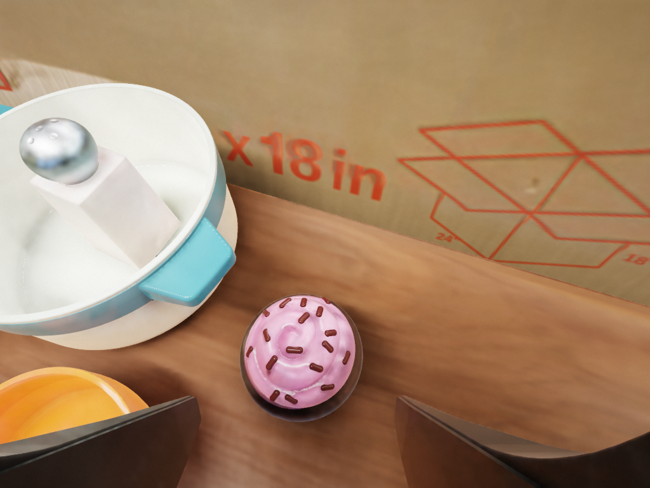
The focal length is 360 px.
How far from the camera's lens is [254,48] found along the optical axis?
187mm

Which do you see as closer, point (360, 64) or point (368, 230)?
point (360, 64)

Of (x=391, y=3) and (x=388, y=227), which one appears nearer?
(x=391, y=3)

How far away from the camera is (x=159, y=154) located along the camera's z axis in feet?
0.73

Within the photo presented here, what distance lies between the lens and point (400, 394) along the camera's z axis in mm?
165

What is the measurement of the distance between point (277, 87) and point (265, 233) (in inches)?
3.21

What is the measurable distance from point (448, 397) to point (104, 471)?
0.14 m

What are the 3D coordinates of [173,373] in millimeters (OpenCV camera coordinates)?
(-72, 62, 172)

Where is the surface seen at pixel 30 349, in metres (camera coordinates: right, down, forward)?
(-0.146, 0.052, 0.179)

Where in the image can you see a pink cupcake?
(317, 352)

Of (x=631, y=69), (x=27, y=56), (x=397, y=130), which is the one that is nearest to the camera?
(x=631, y=69)

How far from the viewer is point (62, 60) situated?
24.0 cm

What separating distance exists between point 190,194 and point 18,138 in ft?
0.28

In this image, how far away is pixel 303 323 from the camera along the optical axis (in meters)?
0.13

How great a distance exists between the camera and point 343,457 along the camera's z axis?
15.4cm

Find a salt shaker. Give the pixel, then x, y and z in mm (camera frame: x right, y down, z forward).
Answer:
[98,208], at (-97, -15, 154)

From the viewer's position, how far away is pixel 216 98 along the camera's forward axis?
22.0 centimetres

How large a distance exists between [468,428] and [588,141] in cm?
15.4

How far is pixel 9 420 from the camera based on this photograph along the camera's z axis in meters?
0.15
